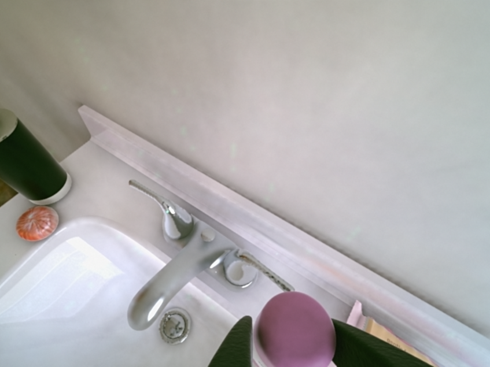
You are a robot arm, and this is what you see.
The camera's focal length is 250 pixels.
You point straight at the black soap dispenser near (24, 157) after moving 28.7cm to the left and 13.2cm up.
The side-to-side move that centers the gripper on the basin stopper near (173, 329) is 12.2cm to the left.
To be level with the black soap dispenser near (24, 157), the gripper must still advance 16.3cm.
The remaining forward travel before the fingers are even with the basin stopper near (173, 329) is 29.1cm.
Compared with the jaws, the faucet handle near (239, 272) is off to the left.
Counting only the direction the gripper points, the faucet handle near (239, 272) is ahead of the jaw tips by 15.2cm.
